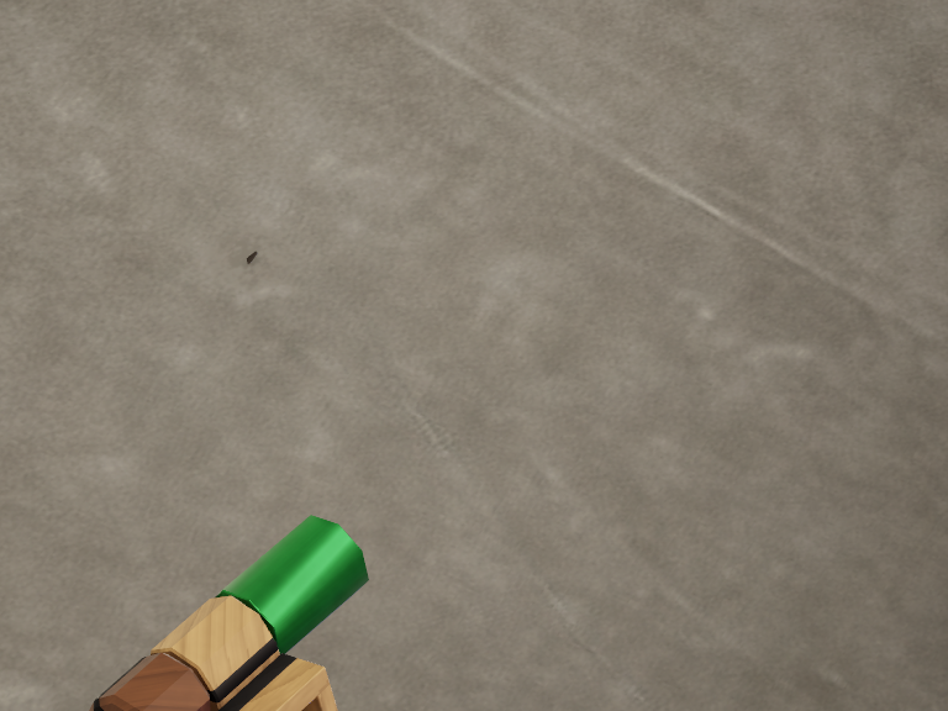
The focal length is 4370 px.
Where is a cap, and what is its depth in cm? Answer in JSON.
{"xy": [316, 562], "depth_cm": 74.1}
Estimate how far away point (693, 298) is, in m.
1.056
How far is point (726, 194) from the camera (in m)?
1.082
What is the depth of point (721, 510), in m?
1.007
